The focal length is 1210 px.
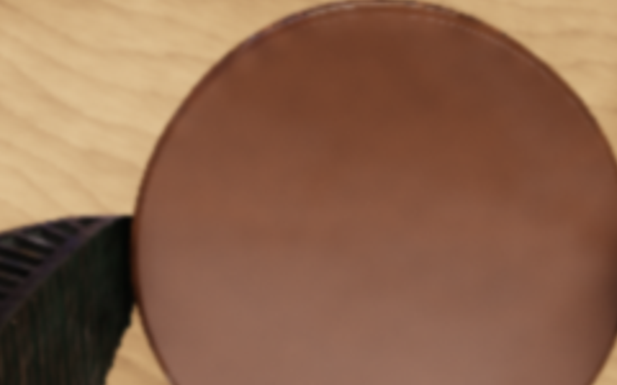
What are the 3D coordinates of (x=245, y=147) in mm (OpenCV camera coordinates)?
(-7, -5, 141)

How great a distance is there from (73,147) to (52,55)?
0.71 inches

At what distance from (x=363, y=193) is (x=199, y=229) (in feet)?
0.07

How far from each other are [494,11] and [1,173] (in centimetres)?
9.9

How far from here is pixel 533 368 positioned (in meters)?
0.14

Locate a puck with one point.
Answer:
(394,209)

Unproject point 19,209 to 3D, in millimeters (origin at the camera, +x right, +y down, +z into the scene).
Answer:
(-56, 3, 236)

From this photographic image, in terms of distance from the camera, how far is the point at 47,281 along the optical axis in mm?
125

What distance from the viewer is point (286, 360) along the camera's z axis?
0.476 feet

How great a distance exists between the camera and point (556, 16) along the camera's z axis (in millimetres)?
226

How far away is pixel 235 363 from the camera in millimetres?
145

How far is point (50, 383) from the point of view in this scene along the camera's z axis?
0.415ft

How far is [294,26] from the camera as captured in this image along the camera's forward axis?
139 mm

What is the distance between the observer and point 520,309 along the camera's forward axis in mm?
143
